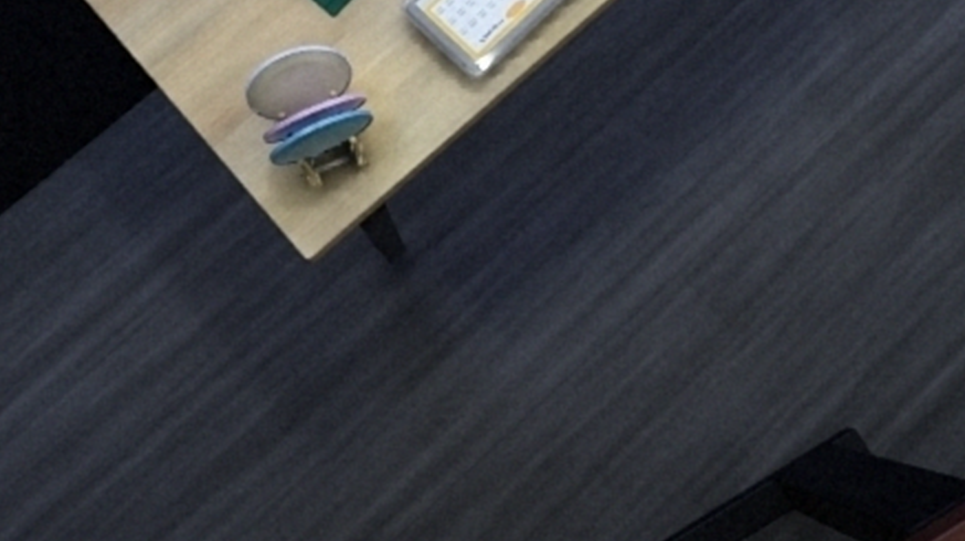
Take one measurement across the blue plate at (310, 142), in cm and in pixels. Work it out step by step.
True span ≈ 11.7 cm
Opposite edges: (269, 158), (372, 116)
Apparent span = √((372 − 269)² + (158 − 116)²) = 111 px
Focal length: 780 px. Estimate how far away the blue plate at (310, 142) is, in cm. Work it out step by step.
Depth = focal length × true span / apparent span = 780 × 11.7 / 111 = 82.2 cm
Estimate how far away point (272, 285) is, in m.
1.767
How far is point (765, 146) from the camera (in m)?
1.793
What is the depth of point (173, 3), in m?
0.946
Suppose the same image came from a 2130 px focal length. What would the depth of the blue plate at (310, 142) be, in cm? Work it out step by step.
Depth = focal length × true span / apparent span = 2130 × 11.7 / 111 = 224.5 cm
